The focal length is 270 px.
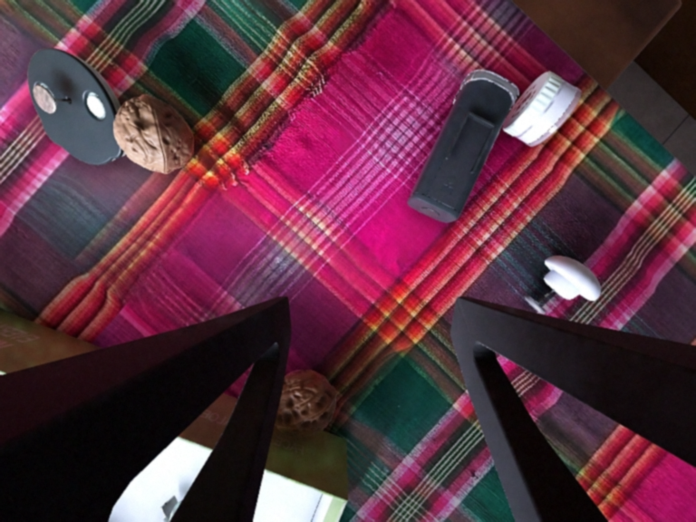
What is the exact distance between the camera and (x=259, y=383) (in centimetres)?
6.5

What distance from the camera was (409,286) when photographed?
0.485 ft

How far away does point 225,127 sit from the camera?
14.3cm

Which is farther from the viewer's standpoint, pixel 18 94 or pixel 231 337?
pixel 18 94

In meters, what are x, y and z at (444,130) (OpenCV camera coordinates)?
(0.046, -0.062, 0.129)

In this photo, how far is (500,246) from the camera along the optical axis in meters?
0.149

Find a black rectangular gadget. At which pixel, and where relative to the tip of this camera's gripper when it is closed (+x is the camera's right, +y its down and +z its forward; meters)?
(435,186), offset (0.033, -0.051, 0.041)

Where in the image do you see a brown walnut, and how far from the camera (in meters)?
(161, 132), 0.115 meters

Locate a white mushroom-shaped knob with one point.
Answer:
(566, 285)

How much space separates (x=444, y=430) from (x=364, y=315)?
0.077 metres

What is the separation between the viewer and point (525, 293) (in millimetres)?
149

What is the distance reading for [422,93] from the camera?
146 millimetres

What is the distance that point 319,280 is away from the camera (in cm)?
14.6

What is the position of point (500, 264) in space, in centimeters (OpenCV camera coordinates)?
(8.4, 0.2, 14.9)

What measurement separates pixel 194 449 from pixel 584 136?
0.885 feet

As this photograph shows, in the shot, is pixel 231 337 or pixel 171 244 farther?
pixel 171 244

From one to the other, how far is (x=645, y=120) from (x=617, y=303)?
1.243 meters

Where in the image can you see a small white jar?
[551,117]

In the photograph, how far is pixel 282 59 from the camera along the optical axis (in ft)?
0.469

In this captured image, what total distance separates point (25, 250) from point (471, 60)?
25.6 cm

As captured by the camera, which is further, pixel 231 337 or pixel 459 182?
pixel 459 182
